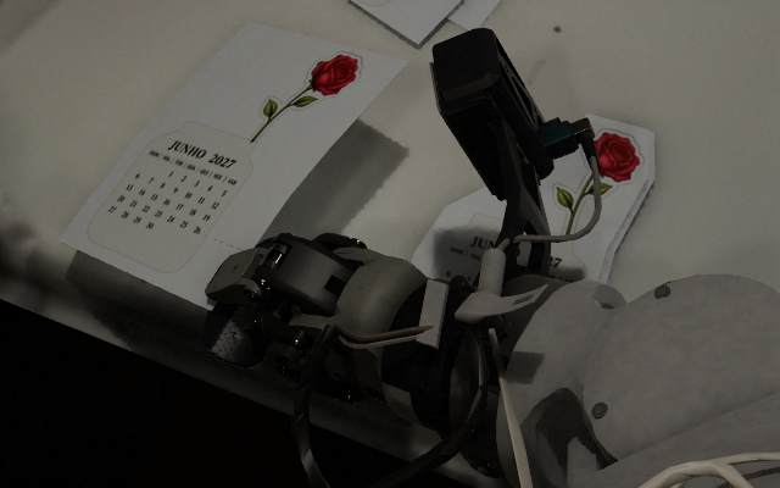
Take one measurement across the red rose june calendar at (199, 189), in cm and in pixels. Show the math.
Physical size ≈ 14.9 cm
Opposite edges: (132, 275), (320, 39)
Size in pixels = √((320 − 132)² + (275 − 39)²) = 302 px
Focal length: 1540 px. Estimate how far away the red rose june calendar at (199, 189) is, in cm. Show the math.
Depth = focal length × physical size ÷ size in pixels = 1540 × 14.9 ÷ 302 = 76.0 cm
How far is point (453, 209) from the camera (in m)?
0.76
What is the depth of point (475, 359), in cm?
50.2
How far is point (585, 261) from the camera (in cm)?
74.0
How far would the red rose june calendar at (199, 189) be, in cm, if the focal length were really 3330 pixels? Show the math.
Depth = focal length × physical size ÷ size in pixels = 3330 × 14.9 ÷ 302 = 164.3 cm
